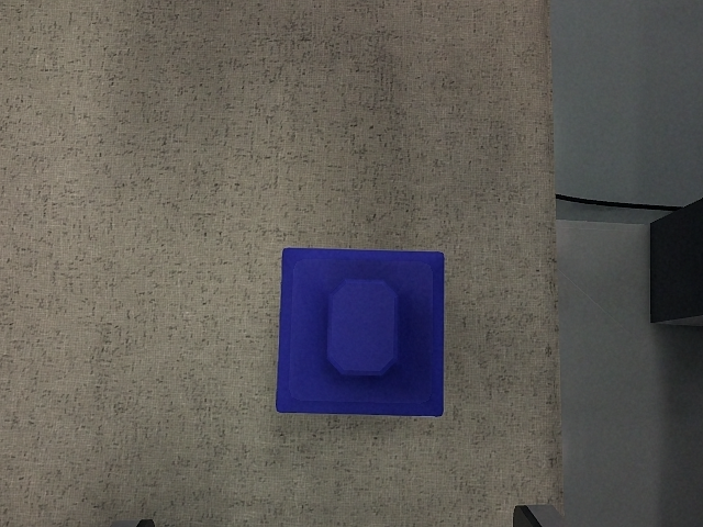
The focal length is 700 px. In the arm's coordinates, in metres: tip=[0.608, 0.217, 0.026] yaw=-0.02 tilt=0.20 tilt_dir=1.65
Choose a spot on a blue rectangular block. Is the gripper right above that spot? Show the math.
Blue rectangular block: at (330, 311)
Spot straight below the gripper: (342, 471)
Gap right in the picture ~ -0.001 m
Gap up in the picture ~ 0.051 m
Picture right, in the arm's axes = (cos(yaw), sin(yaw)) = (cos(-0.02), sin(-0.02)) = (1.000, -0.020)
Picture up, in the arm's axes = (-sin(yaw), cos(yaw)) = (0.020, 1.000)
Move = gap right * picture right + gap up * picture up = -0.001 * (1.000, -0.020) + 0.051 * (0.020, 1.000) = (0.000, 0.051) m
New position = tip + move = (0.608, 0.217) + (0.000, 0.051) = (0.608, 0.268) m
Distance to move = sqrt(0.000**2 + 0.051**2) = 0.051 m
Lined up (within 0.02 m)? 0.051 >= 0.02, so no
